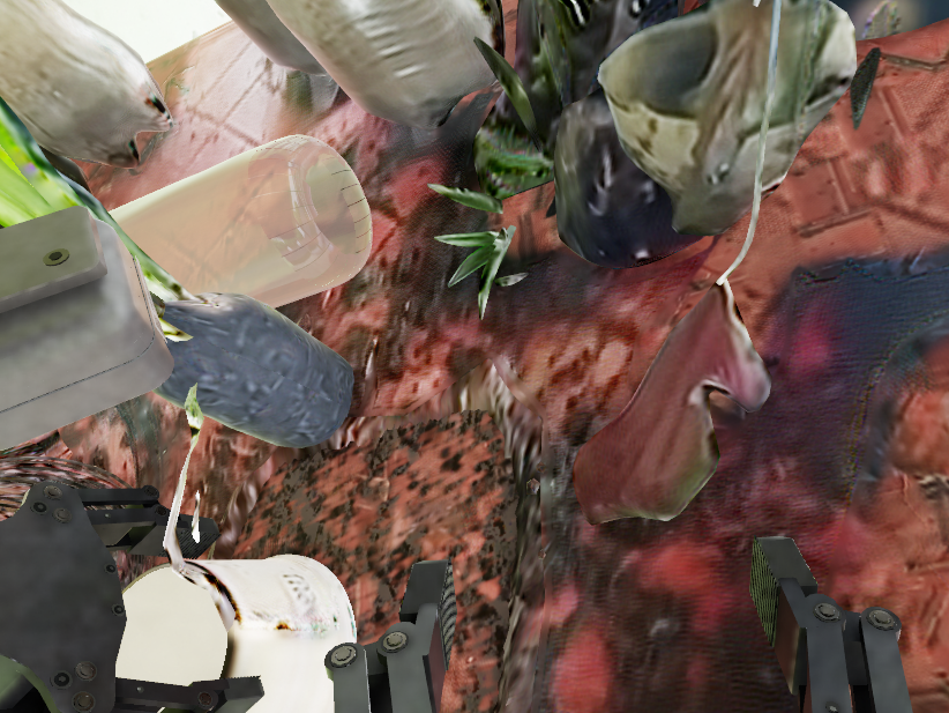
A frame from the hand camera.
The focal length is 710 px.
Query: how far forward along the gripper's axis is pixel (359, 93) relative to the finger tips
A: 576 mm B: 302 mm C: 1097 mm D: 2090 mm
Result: B
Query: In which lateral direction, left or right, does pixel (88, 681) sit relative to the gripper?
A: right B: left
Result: B
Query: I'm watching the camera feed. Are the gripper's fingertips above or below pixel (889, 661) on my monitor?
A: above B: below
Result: A
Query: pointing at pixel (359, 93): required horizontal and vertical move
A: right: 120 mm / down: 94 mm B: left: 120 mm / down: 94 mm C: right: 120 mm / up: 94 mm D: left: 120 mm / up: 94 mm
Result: D
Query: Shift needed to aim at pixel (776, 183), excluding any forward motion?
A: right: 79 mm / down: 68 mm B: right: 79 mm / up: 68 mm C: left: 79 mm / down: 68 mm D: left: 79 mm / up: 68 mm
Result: B
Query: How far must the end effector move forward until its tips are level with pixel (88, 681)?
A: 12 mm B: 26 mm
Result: B
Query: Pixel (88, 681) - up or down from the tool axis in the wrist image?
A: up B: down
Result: B
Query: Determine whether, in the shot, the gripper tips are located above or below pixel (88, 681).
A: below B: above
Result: B
